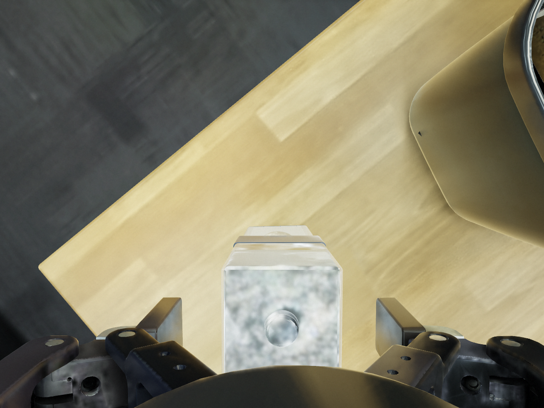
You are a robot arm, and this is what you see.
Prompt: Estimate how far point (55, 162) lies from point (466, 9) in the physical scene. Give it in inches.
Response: 38.4 inches.

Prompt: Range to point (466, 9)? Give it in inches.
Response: 12.0 inches.

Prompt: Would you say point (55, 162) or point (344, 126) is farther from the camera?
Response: Point (55, 162).

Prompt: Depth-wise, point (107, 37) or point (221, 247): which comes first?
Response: Point (221, 247).

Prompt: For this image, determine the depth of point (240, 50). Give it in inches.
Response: 39.9 inches.

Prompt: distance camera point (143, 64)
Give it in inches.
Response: 40.0 inches.

